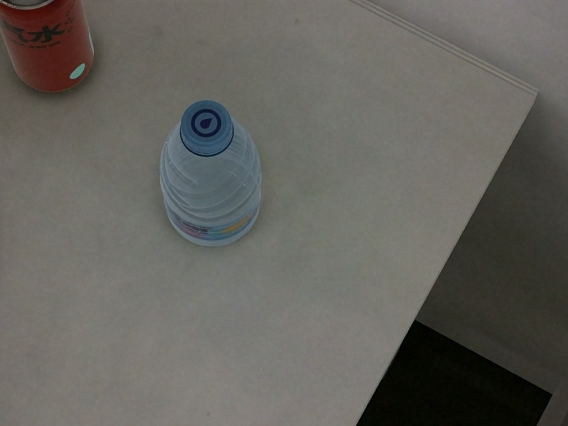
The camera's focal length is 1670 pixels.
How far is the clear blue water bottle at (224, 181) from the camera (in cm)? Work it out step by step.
Actual size ≈ 6.5 cm
Edges: (160, 187), (261, 178)
Size in pixels = √((261 - 160)² + (187 - 178)²) = 101 px
Distance from the camera = focal length · actual size / size in pixels = 1670 · 6.5 / 101 = 107.5 cm
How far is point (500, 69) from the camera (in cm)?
118.5
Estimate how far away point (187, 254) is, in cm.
114.5
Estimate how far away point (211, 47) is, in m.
1.191
